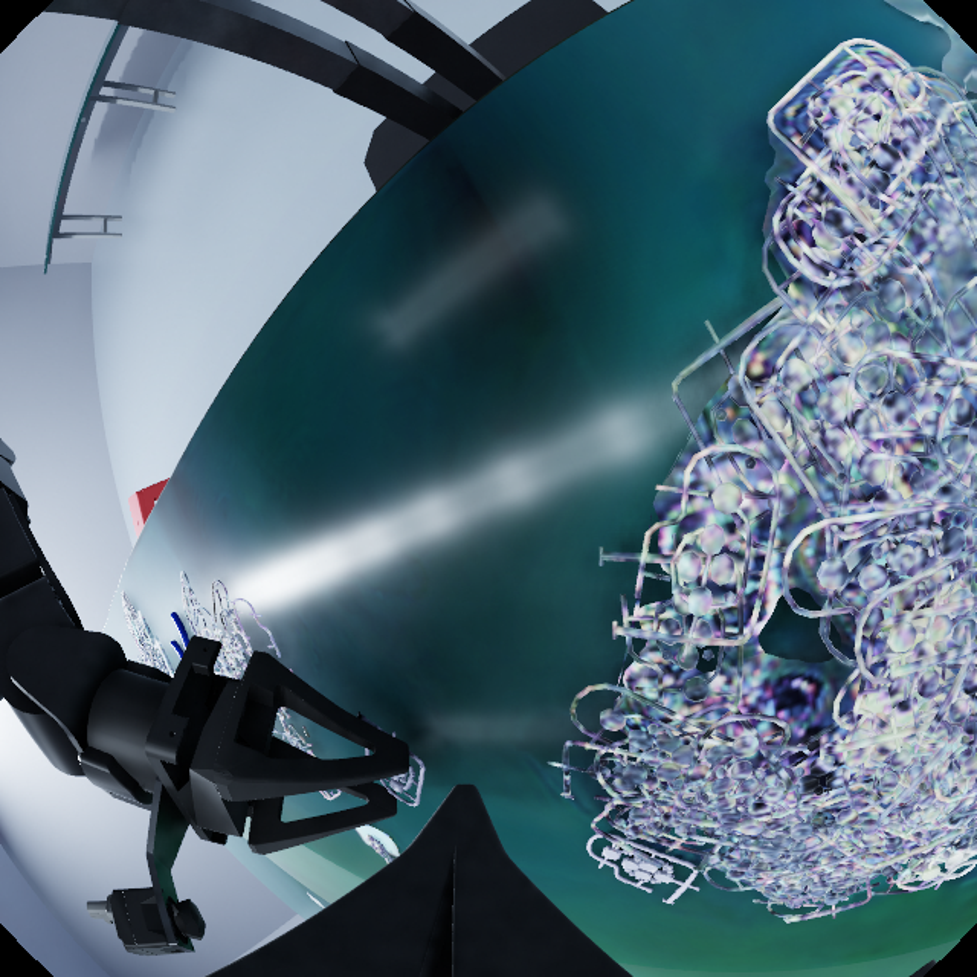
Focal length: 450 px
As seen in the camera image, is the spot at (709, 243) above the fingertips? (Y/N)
Y

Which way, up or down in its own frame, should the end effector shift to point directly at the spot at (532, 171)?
up

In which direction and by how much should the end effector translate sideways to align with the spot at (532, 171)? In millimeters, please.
right 18

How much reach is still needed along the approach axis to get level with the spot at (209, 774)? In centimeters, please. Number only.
3

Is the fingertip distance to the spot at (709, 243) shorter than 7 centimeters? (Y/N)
N

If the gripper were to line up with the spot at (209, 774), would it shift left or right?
left

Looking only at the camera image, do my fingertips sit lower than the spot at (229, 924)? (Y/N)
N

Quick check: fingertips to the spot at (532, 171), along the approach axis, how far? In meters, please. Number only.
0.04

